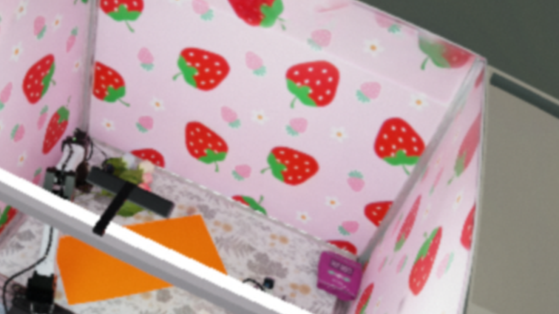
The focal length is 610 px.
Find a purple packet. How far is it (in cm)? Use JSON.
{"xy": [340, 280], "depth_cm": 209.6}
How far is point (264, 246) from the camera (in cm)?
221.7
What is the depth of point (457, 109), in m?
1.685
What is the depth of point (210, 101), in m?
2.106
